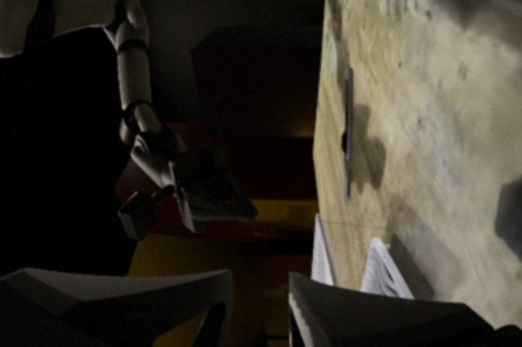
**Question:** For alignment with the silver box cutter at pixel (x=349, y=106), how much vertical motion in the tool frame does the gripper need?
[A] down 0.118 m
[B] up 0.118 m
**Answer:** B

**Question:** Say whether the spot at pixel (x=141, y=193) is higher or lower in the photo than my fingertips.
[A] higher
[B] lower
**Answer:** A

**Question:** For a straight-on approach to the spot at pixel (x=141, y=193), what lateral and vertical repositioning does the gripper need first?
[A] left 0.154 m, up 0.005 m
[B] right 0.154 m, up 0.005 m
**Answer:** A

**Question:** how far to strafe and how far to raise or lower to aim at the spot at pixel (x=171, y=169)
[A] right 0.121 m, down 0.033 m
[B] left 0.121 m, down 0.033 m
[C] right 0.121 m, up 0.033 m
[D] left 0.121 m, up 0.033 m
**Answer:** D

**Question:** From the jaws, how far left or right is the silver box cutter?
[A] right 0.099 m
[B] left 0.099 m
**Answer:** A

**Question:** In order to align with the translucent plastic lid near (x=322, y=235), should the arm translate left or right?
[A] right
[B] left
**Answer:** A

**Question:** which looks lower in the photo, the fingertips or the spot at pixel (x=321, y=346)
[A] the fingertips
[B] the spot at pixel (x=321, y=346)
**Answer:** B

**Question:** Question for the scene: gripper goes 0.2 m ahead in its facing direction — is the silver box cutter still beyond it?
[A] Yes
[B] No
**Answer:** A

